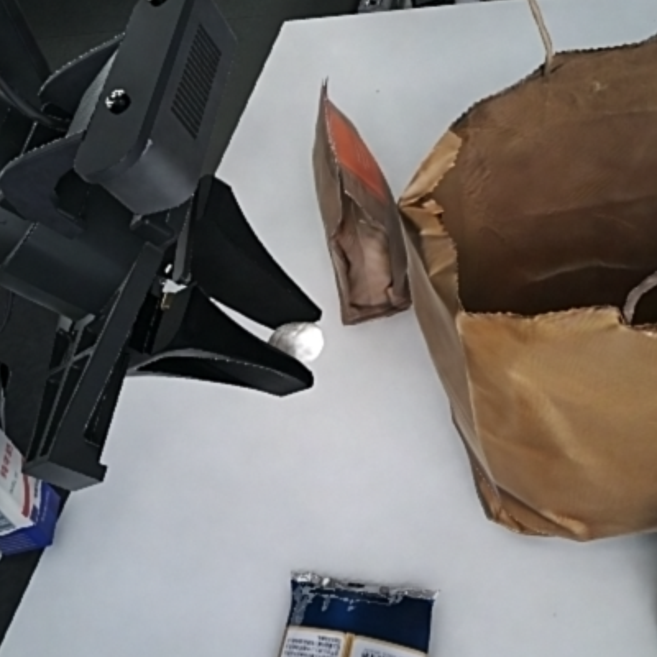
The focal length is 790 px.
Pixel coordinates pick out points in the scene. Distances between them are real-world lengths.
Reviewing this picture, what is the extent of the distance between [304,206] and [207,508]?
326 millimetres

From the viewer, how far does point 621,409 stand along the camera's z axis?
0.370 m

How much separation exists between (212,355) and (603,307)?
159 mm

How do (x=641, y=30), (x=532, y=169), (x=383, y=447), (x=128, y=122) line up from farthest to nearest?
1. (x=641, y=30)
2. (x=383, y=447)
3. (x=532, y=169)
4. (x=128, y=122)

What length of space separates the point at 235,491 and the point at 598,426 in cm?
30.3

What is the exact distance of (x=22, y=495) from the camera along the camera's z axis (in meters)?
0.575

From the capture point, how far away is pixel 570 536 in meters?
0.488

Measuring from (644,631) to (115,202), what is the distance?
40.7 cm

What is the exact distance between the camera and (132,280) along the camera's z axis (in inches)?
9.90

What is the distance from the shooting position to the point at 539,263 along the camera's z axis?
0.542 meters

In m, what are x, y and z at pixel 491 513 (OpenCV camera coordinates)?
(0.110, 0.123, 0.544)

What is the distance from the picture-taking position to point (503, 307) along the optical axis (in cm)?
57.2

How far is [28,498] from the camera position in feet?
1.911

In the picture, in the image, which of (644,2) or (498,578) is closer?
(498,578)

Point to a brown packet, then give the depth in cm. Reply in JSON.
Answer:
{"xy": [357, 261], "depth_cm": 62.9}

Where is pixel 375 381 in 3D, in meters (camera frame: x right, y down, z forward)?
(0.037, 0.042, 0.637)

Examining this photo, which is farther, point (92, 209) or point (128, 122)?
point (92, 209)

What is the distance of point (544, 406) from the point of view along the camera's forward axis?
382 mm
